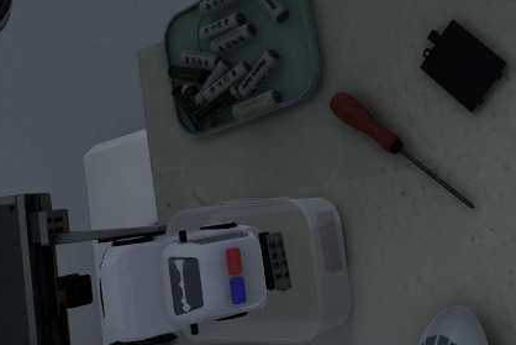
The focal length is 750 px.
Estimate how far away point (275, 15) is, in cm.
64.2
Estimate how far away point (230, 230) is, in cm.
60.4
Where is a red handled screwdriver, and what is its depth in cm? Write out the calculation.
Pixel: (380, 134)
Edges: (333, 97), (471, 207)
Apparent size = sqrt((471 - 333)^2 + (207 - 97)^2) = 176 px
Physical size: about 13.9 cm
Distance = focal length * physical size / apparent size = 750 * 13.9 / 176 = 59.2 cm
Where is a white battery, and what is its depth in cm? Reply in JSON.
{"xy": [264, 62], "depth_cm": 65.0}
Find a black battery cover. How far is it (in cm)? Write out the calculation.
Pixel: (475, 71)
Edges: (441, 86), (478, 39)
Apparent size = sqrt((478 - 441)^2 + (86 - 39)^2) = 60 px
Physical size: about 4.4 cm
Distance = focal length * physical size / apparent size = 750 * 4.4 / 60 = 55.0 cm
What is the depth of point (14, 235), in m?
0.56
